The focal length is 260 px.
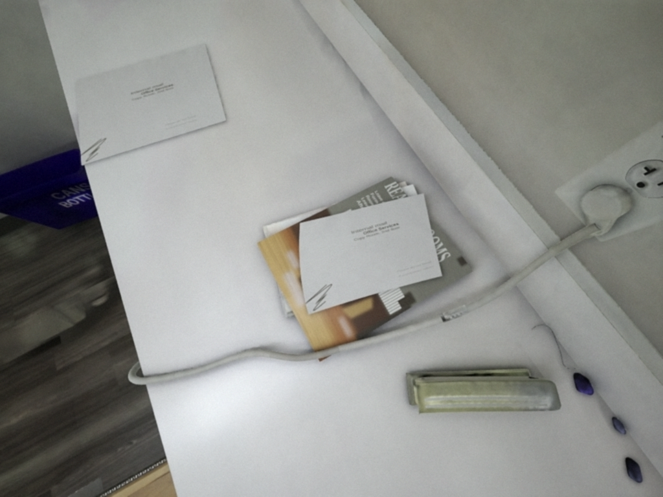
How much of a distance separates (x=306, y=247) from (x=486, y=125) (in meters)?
0.307

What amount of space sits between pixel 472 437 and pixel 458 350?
0.369 feet

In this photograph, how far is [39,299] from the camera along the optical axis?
1342mm

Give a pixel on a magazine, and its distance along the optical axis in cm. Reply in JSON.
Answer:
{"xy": [348, 325], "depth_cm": 38.7}

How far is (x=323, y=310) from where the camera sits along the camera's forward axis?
392mm

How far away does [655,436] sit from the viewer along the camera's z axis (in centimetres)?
31.7

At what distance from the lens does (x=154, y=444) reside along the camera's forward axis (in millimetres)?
1130

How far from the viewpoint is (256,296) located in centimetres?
42.7

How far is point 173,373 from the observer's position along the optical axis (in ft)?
1.271

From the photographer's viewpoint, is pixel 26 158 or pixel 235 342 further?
pixel 26 158

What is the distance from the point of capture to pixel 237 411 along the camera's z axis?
1.244 ft

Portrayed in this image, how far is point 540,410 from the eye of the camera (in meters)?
0.315

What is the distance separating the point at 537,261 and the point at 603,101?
0.555ft

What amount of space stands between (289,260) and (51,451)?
1.631 meters

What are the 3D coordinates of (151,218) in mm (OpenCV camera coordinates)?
(-332, -56, 477)

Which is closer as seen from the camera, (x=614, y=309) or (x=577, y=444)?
(x=614, y=309)

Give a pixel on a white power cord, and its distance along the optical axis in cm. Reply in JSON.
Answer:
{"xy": [458, 310], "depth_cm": 33.4}

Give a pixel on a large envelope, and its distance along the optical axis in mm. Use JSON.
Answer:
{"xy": [132, 116], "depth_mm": 546}

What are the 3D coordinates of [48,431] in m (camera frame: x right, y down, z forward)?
(-1.277, 0.824, 1.163)

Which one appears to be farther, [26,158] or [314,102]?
[26,158]
